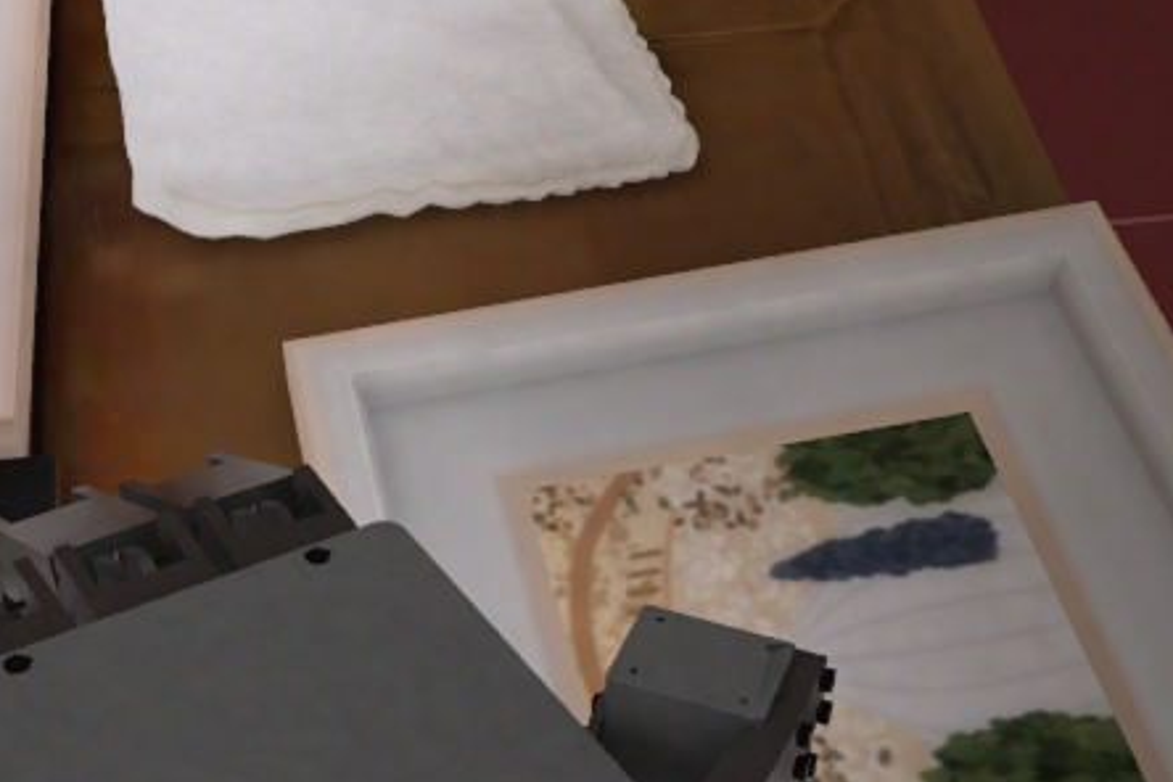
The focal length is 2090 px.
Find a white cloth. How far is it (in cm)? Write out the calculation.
Pixel: (468, 9)
Edges: (119, 90), (628, 17)
Span in pixels = sqrt((628 - 119)^2 + (90 - 17)^2) = 514 px
Physical span ≈ 18.5 cm
Depth = focal length * physical span / span in pixels = 2090 * 18.5 / 514 = 75.2 cm
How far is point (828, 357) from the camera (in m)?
0.636
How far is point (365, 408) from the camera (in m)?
0.638
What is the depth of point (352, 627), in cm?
36.7
